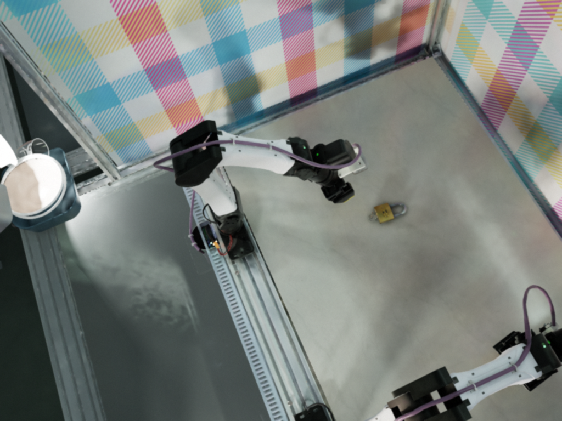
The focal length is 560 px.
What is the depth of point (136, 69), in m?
1.322
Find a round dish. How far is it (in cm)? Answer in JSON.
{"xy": [42, 181], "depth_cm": 154.4}
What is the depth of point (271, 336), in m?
1.389
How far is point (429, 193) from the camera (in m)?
1.496
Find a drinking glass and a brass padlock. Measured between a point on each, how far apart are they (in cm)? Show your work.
Drinking glass: pixel (38, 148), depth ≈ 158.3 cm
Brass padlock: pixel (383, 210), depth ≈ 147.0 cm
Offset across the image ≈ 97.2 cm
Depth offset = 158.3 − 147.0 = 11.3 cm
Total distance = √(offset across the image² + depth offset²) = √(97.2² + 11.3²) = 97.9 cm
